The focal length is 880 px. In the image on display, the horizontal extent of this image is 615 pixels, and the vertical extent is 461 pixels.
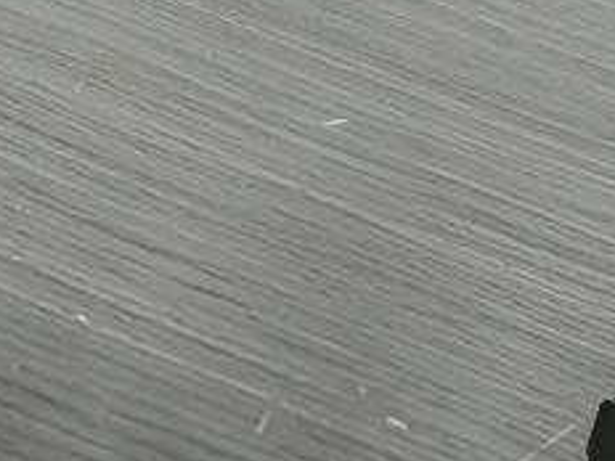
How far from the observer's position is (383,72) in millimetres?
247

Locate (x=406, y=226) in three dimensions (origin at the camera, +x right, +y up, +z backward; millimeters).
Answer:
(24, 1, -221)

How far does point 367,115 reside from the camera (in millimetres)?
237

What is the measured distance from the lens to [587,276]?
22.7cm

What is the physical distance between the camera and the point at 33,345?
7.15 inches

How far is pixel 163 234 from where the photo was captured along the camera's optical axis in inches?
7.98

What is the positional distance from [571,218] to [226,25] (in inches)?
4.19

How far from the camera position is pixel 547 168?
0.244 m

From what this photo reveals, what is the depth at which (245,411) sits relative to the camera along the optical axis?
18.6 cm

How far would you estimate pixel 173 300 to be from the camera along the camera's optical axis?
0.639 ft

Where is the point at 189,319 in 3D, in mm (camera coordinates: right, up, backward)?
(-26, -19, -194)

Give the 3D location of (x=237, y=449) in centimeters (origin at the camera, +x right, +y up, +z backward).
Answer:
(-1.4, -4.3, -18.2)

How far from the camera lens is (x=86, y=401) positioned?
17.9 cm
